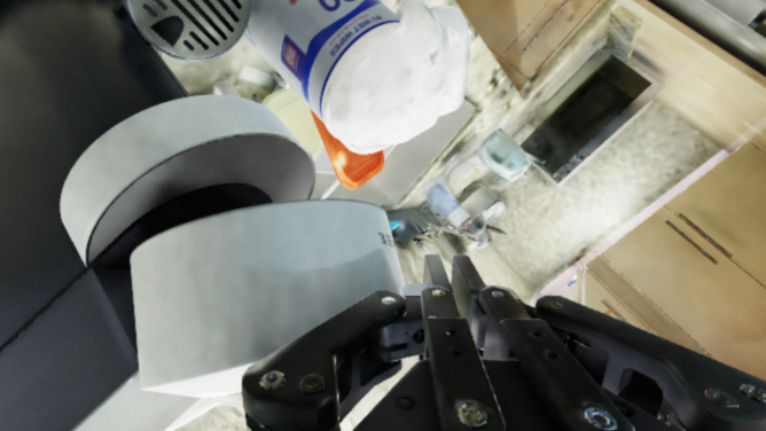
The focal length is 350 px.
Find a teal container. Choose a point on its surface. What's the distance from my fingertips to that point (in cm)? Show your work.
Where the fingertips would meet: pixel (445, 273), depth ≈ 17.0 cm
Teal container: pixel (502, 157), depth ≈ 121.9 cm
Forward = object depth - fingertip depth = 121.9 - 17.0 = 104.9 cm
Right of the fingertips ≈ 39.4 cm
Down from the fingertips ≈ -27.0 cm
Distance = sqrt(forward^2 + right^2 + down^2) = sqrt(104.9^2 + 39.4^2 + (-27.0)^2) = 115.3 cm
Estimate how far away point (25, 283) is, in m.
0.181
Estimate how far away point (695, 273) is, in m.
1.286
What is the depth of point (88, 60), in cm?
21.2
